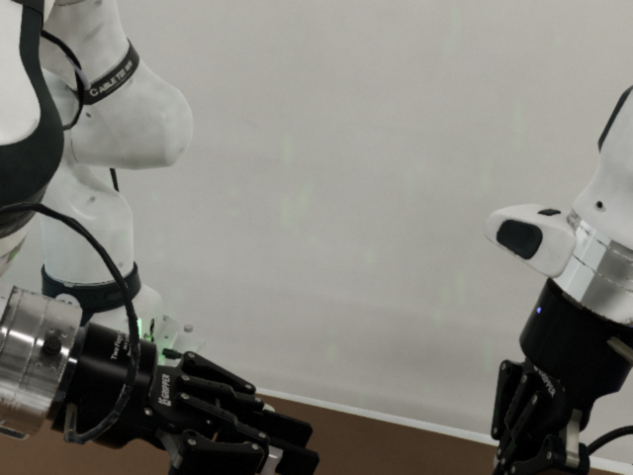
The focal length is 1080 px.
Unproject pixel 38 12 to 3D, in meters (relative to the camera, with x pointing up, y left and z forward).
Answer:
(0.150, 0.186, 0.718)

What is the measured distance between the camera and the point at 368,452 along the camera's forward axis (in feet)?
3.575

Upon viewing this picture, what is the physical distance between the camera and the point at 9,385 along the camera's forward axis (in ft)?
2.161

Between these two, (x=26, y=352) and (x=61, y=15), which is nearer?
(x=26, y=352)

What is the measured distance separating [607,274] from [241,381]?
272 millimetres

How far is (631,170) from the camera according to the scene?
64.5 cm

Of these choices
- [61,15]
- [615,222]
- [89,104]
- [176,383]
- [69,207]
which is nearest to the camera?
[615,222]

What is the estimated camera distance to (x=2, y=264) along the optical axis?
0.725 meters

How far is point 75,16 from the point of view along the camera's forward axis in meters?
1.121

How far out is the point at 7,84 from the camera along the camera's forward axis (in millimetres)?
649

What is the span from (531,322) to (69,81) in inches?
25.93

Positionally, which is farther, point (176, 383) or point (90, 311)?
point (90, 311)

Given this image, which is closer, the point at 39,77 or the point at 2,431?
the point at 39,77

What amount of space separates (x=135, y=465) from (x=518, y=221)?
517 millimetres

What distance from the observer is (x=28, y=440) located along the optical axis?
1.076 metres

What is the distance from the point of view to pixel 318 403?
1.176 meters

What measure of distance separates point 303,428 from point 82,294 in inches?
24.26

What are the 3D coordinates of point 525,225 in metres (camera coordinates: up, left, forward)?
(0.008, -0.136, 0.699)

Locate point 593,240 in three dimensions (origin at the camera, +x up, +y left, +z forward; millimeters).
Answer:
(-2, -171, 664)

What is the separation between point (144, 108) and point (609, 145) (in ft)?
2.217

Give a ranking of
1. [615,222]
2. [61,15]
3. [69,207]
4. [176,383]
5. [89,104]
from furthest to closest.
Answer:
[69,207] → [89,104] → [61,15] → [176,383] → [615,222]

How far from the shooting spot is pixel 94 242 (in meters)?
0.586

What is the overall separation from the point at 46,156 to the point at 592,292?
345mm
